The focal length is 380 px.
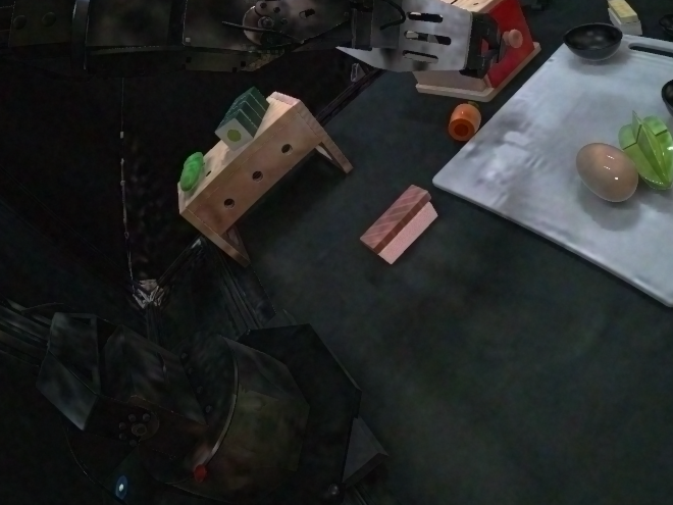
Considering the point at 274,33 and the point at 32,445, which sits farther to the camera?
the point at 32,445

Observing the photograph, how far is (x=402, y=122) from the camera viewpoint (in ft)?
1.682

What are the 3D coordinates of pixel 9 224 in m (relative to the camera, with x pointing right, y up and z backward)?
(-0.494, 0.046, -0.417)

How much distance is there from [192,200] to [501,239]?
35.2cm

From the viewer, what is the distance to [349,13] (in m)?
0.205

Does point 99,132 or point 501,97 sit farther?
point 99,132

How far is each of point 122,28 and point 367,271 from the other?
30.1cm

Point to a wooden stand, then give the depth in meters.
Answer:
[202, 199], 0.444 meters

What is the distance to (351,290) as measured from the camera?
14.73 inches

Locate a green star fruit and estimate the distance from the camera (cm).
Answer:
(657, 167), 20.7 cm

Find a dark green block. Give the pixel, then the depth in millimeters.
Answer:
(231,133), 433 millimeters

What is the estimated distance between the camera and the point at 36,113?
432mm

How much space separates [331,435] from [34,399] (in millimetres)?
316

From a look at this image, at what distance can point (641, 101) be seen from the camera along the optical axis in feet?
0.908

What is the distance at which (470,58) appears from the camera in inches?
8.50

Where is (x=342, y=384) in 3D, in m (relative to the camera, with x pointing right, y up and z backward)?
(0.004, -0.098, -0.270)

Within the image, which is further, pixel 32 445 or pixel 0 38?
pixel 32 445

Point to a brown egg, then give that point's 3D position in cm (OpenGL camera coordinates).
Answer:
(603, 175), at (19.9, 5.9, -22.9)

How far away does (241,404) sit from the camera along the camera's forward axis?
0.731 ft

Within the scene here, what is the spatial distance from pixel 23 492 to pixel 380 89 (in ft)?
2.448

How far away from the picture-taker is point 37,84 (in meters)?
0.414
